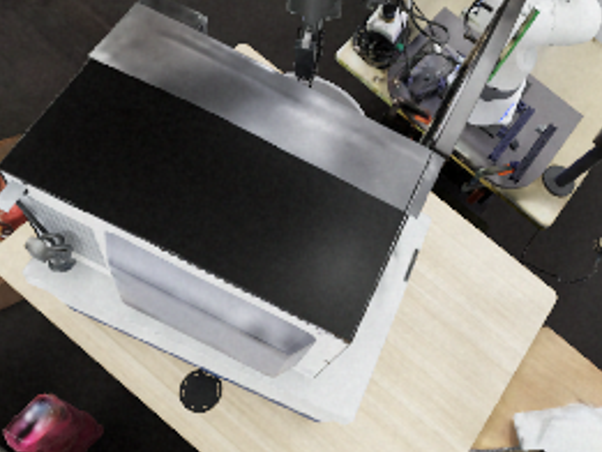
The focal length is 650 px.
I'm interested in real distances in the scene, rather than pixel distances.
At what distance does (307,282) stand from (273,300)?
0.142ft

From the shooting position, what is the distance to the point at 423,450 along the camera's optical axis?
1.246m

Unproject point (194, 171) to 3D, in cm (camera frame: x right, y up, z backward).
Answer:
(-11.9, 6.3, -75.6)

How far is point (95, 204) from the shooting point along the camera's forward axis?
727 mm

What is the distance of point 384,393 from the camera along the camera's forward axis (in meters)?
1.273

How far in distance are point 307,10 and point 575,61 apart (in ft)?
3.655

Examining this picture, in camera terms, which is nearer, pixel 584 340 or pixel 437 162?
pixel 437 162

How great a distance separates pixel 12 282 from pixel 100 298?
38.3cm

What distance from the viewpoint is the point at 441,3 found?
1.678 meters

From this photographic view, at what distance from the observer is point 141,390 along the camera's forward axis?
122.2 cm

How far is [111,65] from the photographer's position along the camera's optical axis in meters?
0.790

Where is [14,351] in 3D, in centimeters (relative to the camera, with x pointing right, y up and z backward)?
(-80.2, -35.1, -198.0)

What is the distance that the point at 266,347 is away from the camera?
0.765 metres

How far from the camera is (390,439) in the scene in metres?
1.246

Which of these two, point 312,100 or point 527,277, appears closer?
point 312,100

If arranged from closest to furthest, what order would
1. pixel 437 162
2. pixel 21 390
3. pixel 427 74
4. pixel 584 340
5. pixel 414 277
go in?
pixel 437 162 → pixel 414 277 → pixel 427 74 → pixel 21 390 → pixel 584 340

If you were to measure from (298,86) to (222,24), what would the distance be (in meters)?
1.756

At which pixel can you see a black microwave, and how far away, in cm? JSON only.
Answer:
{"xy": [250, 201], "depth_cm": 75.2}
